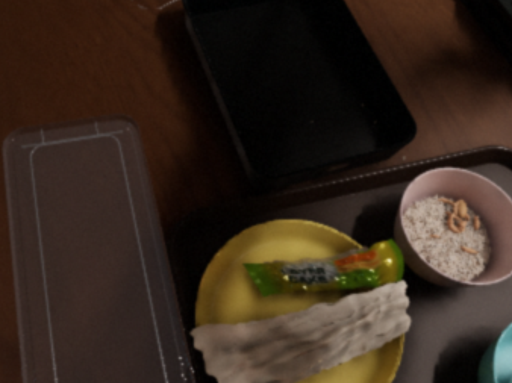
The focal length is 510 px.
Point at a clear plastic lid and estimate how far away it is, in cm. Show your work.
Location: (84, 347)
Opposite edges: (15, 305), (170, 273)
Size in the image = sqrt((170 - 15)^2 + (305 - 273)^2) = 158 px
Real size ≈ 14.2 cm
Depth = focal length * real size / size in the image = 510 * 14.2 / 158 = 45.8 cm
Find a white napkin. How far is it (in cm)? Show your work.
Location: (268, 348)
Opposite edges: (206, 364), (410, 318)
Size in the image = sqrt((410 - 206)^2 + (364 - 318)^2) = 209 px
Real size ≈ 18.0 cm
Depth = focal length * real size / size in the image = 510 * 18.0 / 209 = 43.9 cm
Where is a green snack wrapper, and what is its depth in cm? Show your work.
Location: (365, 262)
Opposite edges: (256, 284), (402, 260)
Size in the image = sqrt((402 - 256)^2 + (284 - 260)^2) = 148 px
Real size ≈ 13.4 cm
Depth = focal length * real size / size in the image = 510 * 13.4 / 148 = 46.2 cm
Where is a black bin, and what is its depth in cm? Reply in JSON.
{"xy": [273, 61], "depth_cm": 59.7}
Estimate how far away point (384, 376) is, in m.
0.431
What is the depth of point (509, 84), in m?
0.615
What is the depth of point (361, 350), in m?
0.430
